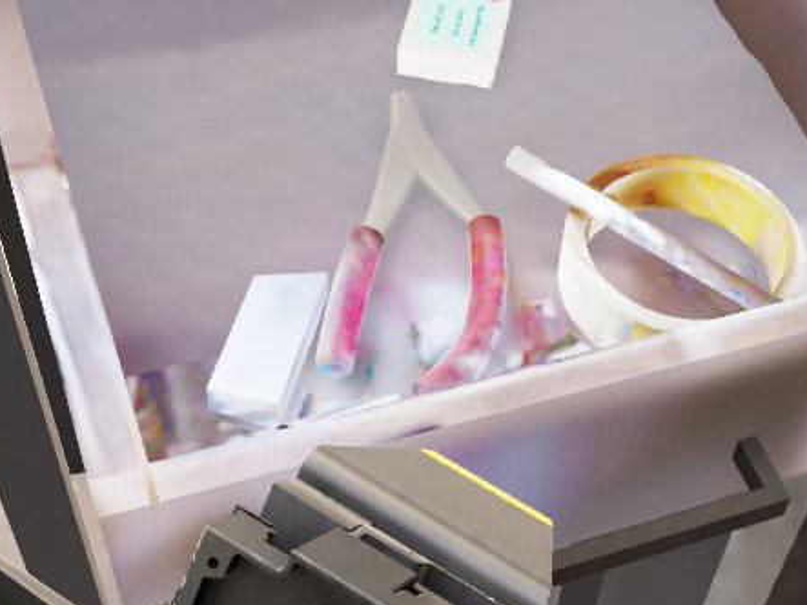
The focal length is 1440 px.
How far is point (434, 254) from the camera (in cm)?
49.8
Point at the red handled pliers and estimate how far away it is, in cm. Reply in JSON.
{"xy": [436, 174], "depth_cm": 51.1}
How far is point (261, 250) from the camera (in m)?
0.49
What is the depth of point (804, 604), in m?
0.81
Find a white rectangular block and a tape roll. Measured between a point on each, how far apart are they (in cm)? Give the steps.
White rectangular block: pixel (270, 358), depth: about 44.9 cm
Tape roll: pixel (745, 217), depth: about 51.3 cm
Difference across the image: about 16.3 cm
Depth difference = 51.3 - 44.9 = 6.4 cm
Straight-line distance = sqrt(difference across the image^2 + depth difference^2) = sqrt(16.3^2 + 6.4^2) = 17.5 cm
